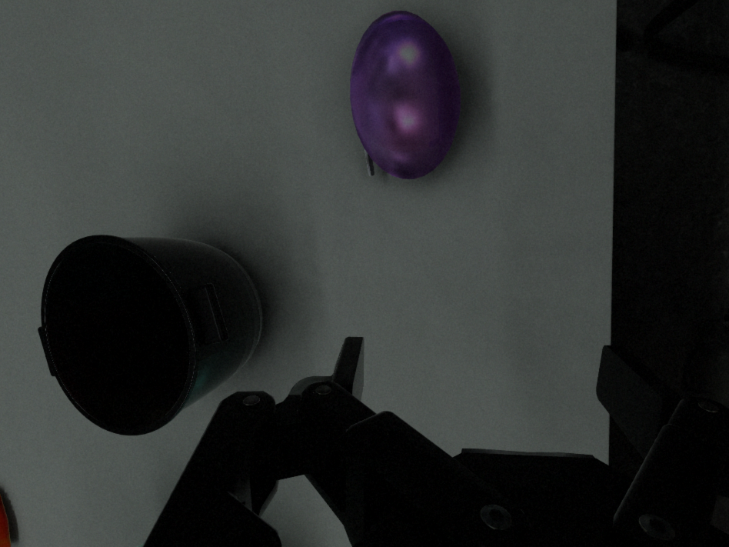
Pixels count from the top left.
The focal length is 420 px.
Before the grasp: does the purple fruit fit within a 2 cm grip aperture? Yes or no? no
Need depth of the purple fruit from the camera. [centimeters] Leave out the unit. 20.5
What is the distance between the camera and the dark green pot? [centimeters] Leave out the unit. 31.0
